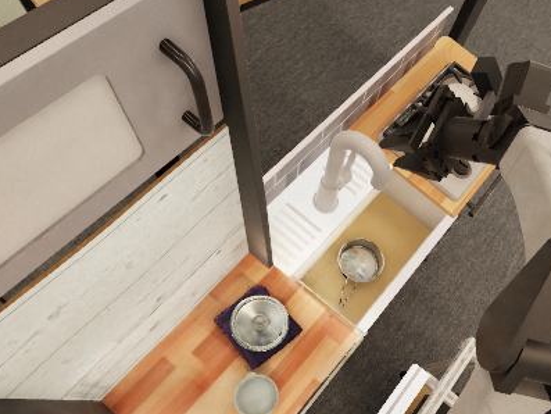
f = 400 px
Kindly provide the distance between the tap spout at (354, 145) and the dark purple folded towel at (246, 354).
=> 0.363 meters
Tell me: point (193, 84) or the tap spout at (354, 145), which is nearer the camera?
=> point (193, 84)
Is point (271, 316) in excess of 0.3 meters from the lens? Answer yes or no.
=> yes
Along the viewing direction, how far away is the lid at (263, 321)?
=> 0.638 meters
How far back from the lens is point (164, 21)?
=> 0.296 meters
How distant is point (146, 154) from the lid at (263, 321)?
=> 0.367 meters
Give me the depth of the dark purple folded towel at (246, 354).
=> 0.626 meters
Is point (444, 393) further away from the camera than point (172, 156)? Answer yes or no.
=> yes
